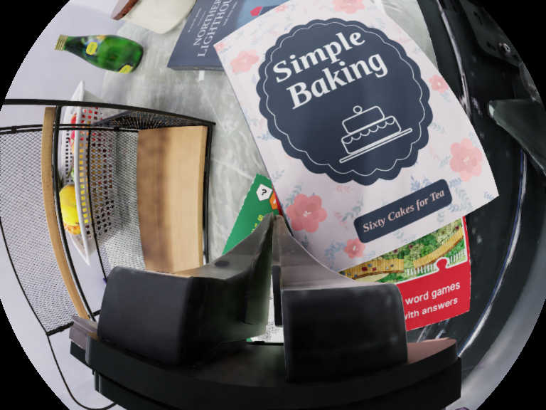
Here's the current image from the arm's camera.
Of the spot at (92, 246) and the spot at (480, 154), the lower depth value goes to the spot at (480, 154).
From the viewpoint of this photo, the spot at (324, 258) is 4.1 inches away.
Checking the wire mesh shelf located at (160, 150) against the spot at (372, 162), the farther from the camera turns out to be the wire mesh shelf located at (160, 150).
The range from the camera to the green glass bottle located at (109, 56) is 7.3 inches.
